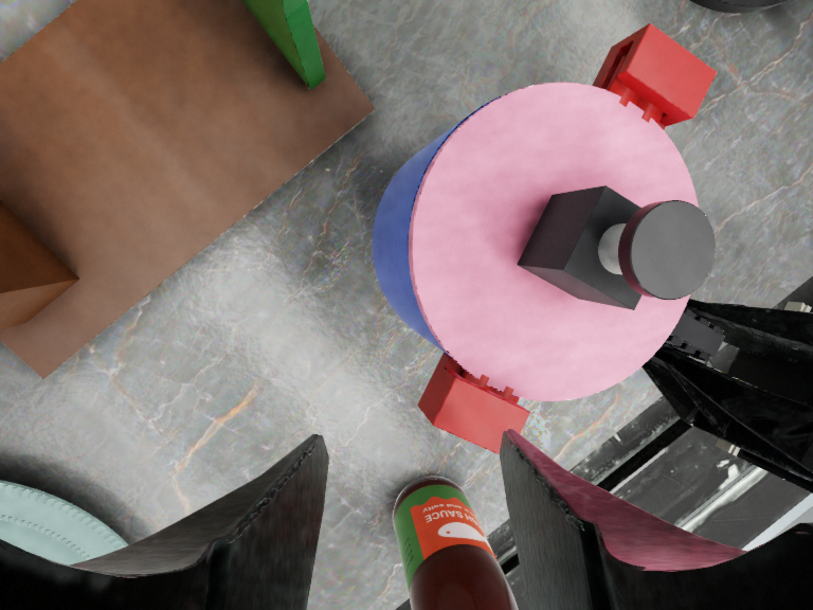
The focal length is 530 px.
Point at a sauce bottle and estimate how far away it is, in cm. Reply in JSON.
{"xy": [422, 512], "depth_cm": 30.4}
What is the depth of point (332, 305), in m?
0.308
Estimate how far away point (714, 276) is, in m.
0.344
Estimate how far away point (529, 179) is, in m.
0.171
